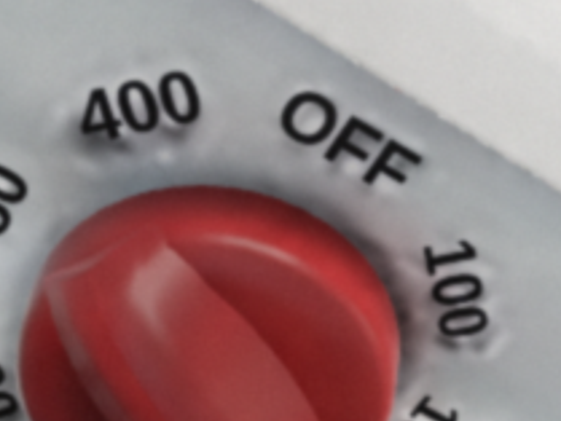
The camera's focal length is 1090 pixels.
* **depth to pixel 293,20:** 8 centimeters
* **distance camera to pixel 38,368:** 11 centimeters
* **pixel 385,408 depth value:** 11 centimeters
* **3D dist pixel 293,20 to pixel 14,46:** 3 centimeters
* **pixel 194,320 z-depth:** 10 centimeters
